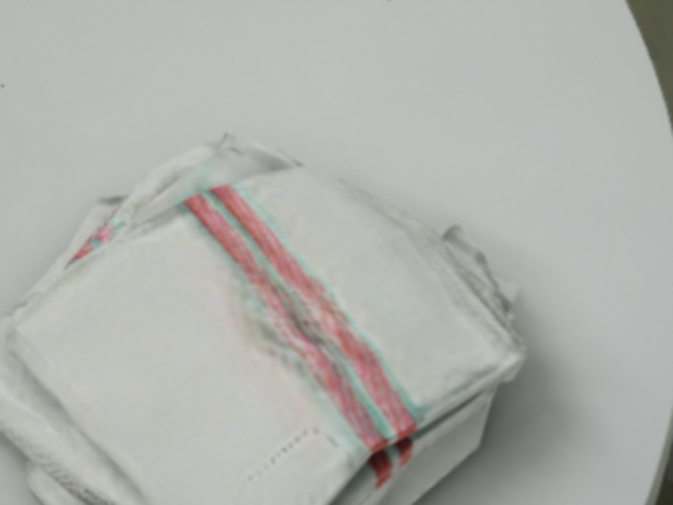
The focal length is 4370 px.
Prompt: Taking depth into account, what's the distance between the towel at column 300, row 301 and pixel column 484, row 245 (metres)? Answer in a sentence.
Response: The distance from the towel at column 300, row 301 to pixel column 484, row 245 is 0.15 m.

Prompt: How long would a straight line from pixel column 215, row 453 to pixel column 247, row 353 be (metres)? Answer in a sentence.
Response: From pixel column 215, row 453 to pixel column 247, row 353 it is 0.05 m.

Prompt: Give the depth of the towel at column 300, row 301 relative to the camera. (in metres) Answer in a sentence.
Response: In camera coordinates, the towel at column 300, row 301 has a depth of 1.93 m.

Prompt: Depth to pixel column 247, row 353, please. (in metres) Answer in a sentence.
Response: As far as I can tell, pixel column 247, row 353 is 1.91 m from the camera.

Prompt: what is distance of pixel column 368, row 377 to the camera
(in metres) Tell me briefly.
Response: Pixel column 368, row 377 sits 1.91 m from the camera.

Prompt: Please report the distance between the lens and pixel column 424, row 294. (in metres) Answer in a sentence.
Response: Along the camera's viewing axis, pixel column 424, row 294 is 1.95 m out.

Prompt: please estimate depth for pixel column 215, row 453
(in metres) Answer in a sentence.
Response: The camera sees pixel column 215, row 453 at a depth of 1.90 m.

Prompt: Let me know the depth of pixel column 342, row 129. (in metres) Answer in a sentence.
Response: Measured from the camera, pixel column 342, row 129 is 2.09 m away.

